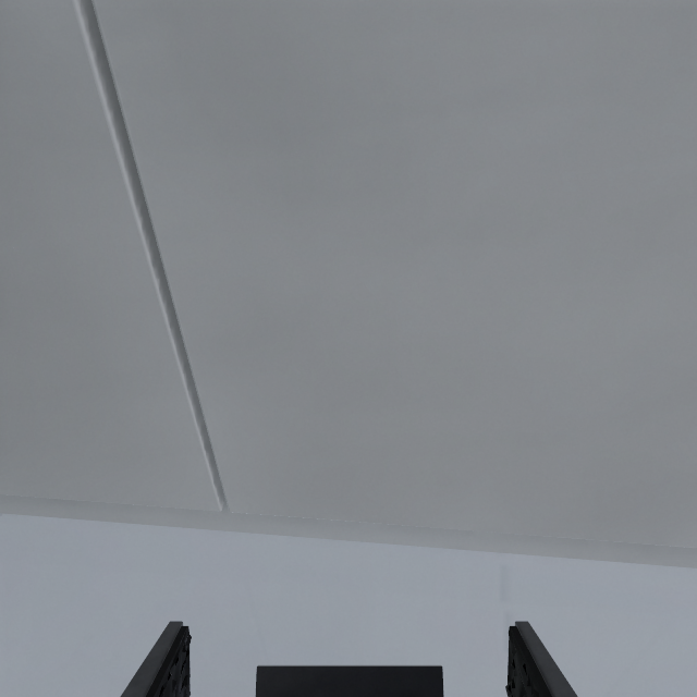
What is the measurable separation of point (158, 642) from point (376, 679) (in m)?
0.116

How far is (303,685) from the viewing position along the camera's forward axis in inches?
3.87

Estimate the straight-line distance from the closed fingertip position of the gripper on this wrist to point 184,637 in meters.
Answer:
0.049

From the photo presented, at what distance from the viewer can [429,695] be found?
0.098 m

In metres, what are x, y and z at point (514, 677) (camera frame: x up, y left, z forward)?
(-0.095, -0.048, 0.197)

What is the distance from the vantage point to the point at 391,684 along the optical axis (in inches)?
3.87

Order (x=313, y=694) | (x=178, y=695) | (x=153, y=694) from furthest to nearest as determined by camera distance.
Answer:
(x=178, y=695), (x=153, y=694), (x=313, y=694)

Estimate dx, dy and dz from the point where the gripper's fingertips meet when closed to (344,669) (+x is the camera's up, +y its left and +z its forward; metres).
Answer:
(0.047, 0.001, -0.106)

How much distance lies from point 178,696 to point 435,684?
11.9 cm

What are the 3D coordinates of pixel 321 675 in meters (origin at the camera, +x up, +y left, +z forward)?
(-0.047, 0.004, 0.099)

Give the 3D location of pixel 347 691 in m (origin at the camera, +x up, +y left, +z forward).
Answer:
(-0.049, 0.000, 0.098)

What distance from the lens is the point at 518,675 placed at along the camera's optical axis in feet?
0.626

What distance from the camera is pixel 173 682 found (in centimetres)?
18.5

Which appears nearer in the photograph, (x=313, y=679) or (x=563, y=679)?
(x=313, y=679)

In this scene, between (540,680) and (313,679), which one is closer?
(313,679)

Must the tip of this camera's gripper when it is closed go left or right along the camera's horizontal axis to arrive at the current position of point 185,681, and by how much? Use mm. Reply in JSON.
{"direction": "left", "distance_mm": 47}

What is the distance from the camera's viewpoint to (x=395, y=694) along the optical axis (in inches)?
3.86

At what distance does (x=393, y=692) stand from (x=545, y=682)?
3.71 inches

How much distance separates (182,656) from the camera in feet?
0.644

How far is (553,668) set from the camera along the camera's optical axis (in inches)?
7.04

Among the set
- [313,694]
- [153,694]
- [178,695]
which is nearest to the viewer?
[313,694]

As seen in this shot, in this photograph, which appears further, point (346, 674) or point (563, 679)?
point (563, 679)

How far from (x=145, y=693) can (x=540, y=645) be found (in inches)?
4.18

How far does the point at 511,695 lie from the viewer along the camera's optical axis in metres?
0.201

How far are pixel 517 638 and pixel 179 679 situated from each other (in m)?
0.096
